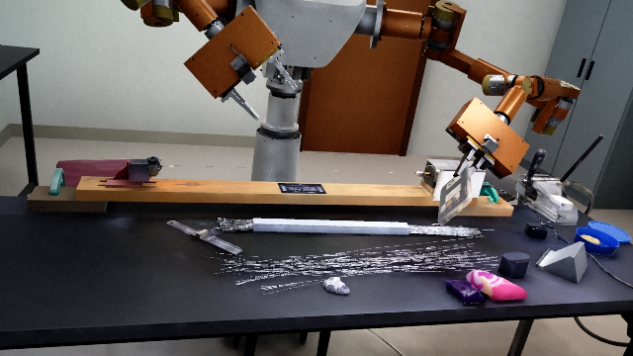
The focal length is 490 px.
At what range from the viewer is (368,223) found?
1.030 metres

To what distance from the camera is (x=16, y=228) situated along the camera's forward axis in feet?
2.831

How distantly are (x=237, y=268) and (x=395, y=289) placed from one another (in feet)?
0.899

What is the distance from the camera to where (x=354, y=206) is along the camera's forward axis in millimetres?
1143

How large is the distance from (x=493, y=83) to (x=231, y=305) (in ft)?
2.515

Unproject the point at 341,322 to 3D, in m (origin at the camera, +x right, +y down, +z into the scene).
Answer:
(0.040, 0.228, 0.773)

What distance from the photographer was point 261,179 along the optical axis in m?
1.748

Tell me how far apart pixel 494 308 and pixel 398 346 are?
1.172 meters

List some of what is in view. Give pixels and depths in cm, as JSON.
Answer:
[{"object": "pink packet", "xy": [482, 279], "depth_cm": 87.2}, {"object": "grey metal machine", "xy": [553, 204], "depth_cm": 120.9}, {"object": "long white bar", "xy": [339, 225], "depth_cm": 100.4}, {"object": "long wooden plank", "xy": [183, 189], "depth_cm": 99.1}, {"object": "blue tub", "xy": [605, 242], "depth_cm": 113.3}]

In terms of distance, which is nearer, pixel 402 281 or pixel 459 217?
pixel 402 281

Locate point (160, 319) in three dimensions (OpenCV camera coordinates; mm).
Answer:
(-222, 202, 699)

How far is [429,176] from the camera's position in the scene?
1146 millimetres

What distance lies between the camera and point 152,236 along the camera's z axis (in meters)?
0.900

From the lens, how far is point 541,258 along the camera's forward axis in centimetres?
100.6

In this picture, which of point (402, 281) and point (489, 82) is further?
point (489, 82)

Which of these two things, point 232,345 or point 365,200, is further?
point 232,345

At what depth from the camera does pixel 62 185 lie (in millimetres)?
997

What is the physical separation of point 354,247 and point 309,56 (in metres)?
0.758
